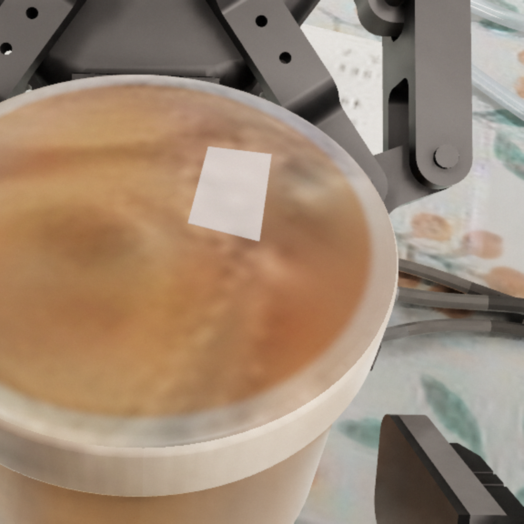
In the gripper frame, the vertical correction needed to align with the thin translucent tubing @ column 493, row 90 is 0.06m up.
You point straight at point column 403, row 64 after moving 0.06m to the right and 0.07m up.
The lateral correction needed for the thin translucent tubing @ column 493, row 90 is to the right.
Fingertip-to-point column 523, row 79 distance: 0.37m.
